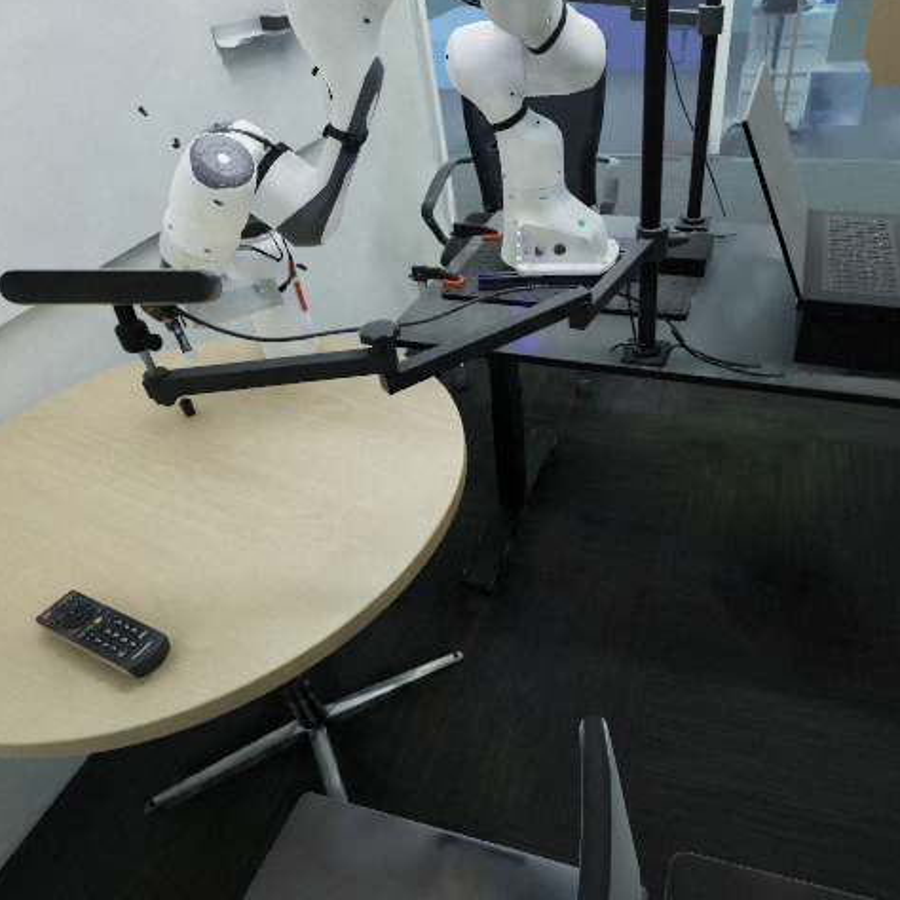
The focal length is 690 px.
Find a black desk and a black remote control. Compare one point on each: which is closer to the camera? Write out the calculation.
Black desk: pixel (692, 281), depth ≈ 125.4 cm
Black remote control: pixel (103, 621), depth ≈ 72.6 cm
Compare the depths: 72.6 < 125.4
Answer: black remote control
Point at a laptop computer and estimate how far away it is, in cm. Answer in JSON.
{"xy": [883, 257], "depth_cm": 106.0}
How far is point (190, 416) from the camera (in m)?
1.057
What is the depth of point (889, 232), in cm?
113.0
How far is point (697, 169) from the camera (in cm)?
139.8
